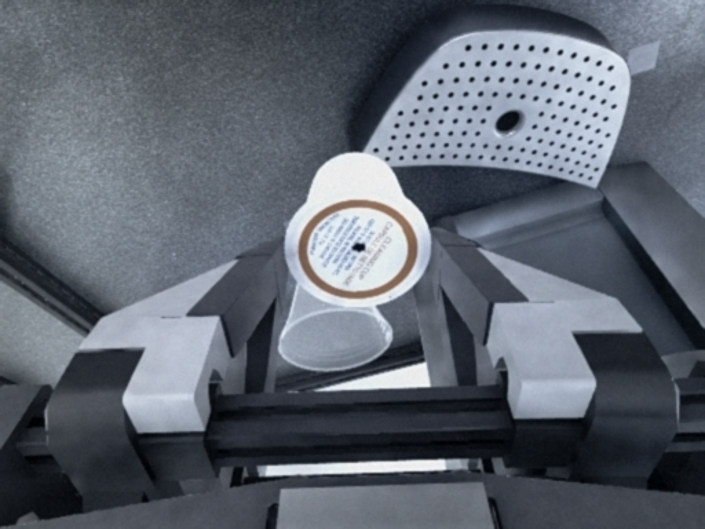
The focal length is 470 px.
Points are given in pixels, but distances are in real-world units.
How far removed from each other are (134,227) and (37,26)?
15.4cm

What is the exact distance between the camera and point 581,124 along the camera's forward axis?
1.004ft

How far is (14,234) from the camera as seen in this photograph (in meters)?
0.362

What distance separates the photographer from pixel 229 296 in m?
0.102

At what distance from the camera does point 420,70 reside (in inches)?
10.40

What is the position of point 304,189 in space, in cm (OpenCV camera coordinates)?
(-3.7, -5.8, 36.2)

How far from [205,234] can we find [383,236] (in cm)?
26.2

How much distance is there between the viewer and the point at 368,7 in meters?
0.268

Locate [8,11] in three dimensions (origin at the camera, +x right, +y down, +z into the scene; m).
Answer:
(-0.182, -0.134, 0.248)

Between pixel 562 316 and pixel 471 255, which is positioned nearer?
pixel 562 316

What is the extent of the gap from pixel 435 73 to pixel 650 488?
0.746 feet

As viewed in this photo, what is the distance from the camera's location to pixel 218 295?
0.103 metres

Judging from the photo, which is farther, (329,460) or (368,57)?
(368,57)

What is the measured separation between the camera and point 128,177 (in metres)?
0.334

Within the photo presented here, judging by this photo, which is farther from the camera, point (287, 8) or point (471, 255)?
point (287, 8)

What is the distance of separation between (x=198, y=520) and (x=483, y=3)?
0.981ft

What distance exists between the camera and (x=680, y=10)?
0.954 ft
